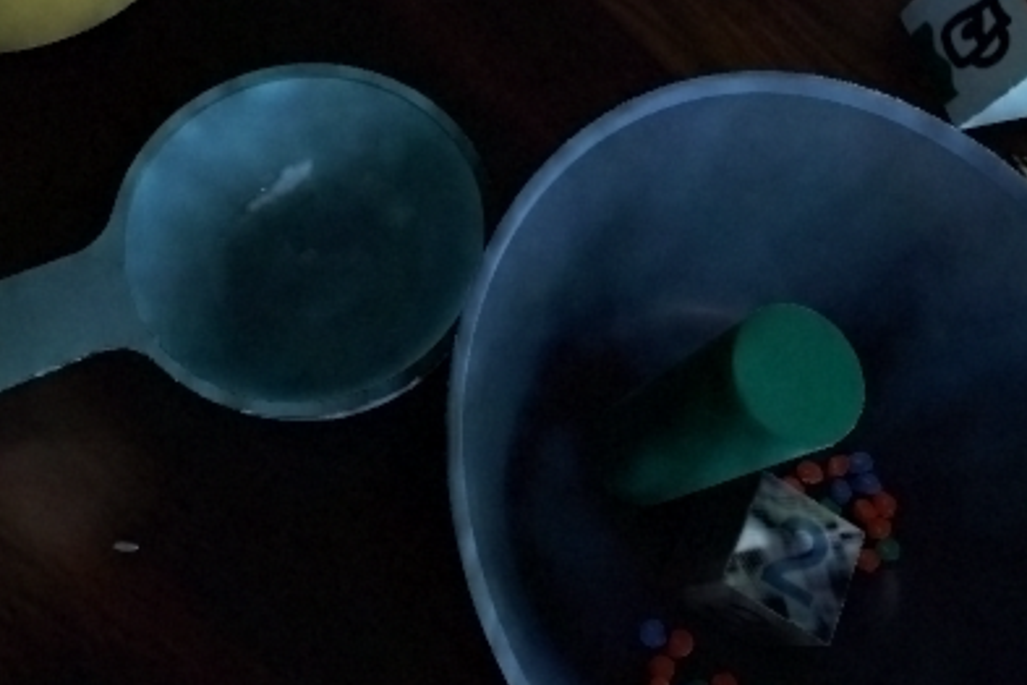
**Tell me the distance from the viewpoint to the teal measuring cup near (312, 200).**
197 mm.

**For a two-finger grasp, how wide is the number block near (764, 542)?**
41 mm.

**Please report the distance between the lens and the number block near (764, 542).**
179 mm.

